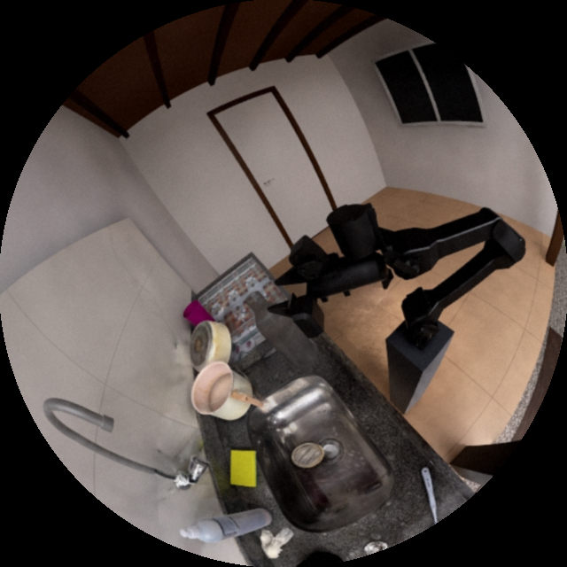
<question>closest to cam between the round cream-white disc seen at (306, 452) and the chrome tap seen at (182, 480)?</question>
<answer>the chrome tap</answer>
<question>Please compute the straight-line distance between the magenta beaker seen at (197, 309) and the chrome tap seen at (182, 480). Give it in centimeters.</question>
<answer>67.6 cm</answer>
<question>depth from camera for the steel sink seen at (367, 474)
Give it in centimeters.</question>
<answer>32.6 cm</answer>
<question>The spot at pixel (317, 495) or the magenta beaker seen at (197, 309), farther from camera?</question>
<answer>the magenta beaker seen at (197, 309)</answer>
<question>Is it the case that the cream pot seen at (219, 392) is closer to the camera than the spot at pixel (440, 238)? (Y/N)</question>
<answer>N</answer>
<question>Which has more distance from the camera: the spot at pixel (306, 486) or the spot at pixel (303, 500)?</question>
<answer>the spot at pixel (306, 486)</answer>
<question>distance camera the spot at pixel (232, 295)
Give it in centimeters.</question>
<answer>98.6 cm</answer>
